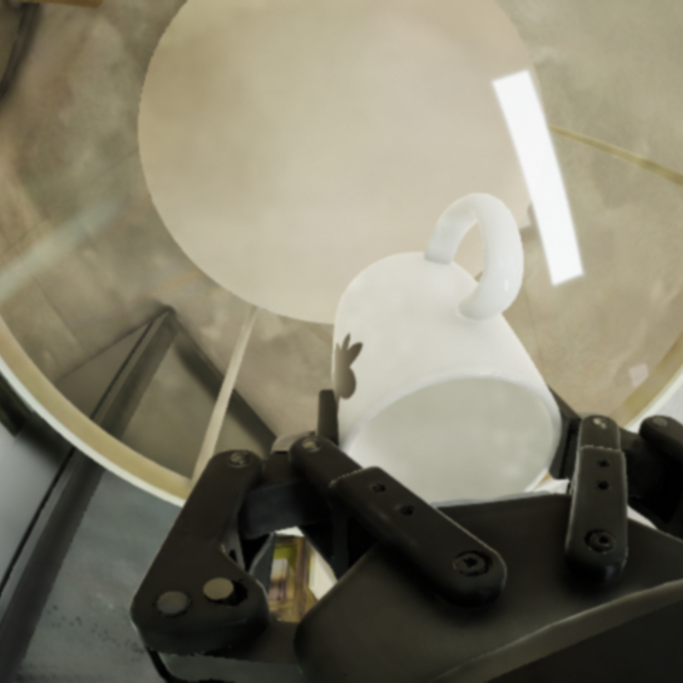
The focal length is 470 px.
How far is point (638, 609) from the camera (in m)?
0.033
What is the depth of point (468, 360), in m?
0.117
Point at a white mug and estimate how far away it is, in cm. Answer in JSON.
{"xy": [473, 434], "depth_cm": 17.7}
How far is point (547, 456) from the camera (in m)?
0.134
